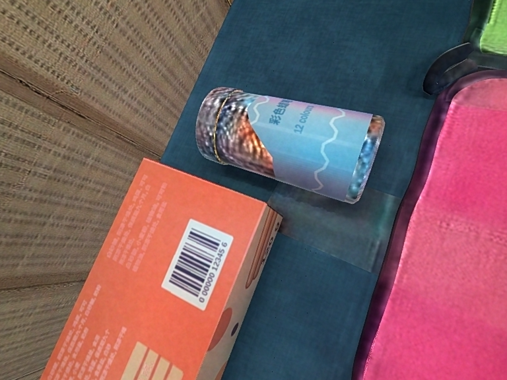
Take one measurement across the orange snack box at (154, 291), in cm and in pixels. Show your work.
Real size ~ 9.9 cm
Endpoints: (92, 267), (241, 325)
Size in pixels = sqrt((241 - 92)**2 + (325 - 267)**2) = 160 px
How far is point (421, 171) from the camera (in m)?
0.16
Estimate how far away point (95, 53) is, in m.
0.57
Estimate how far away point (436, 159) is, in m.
0.16
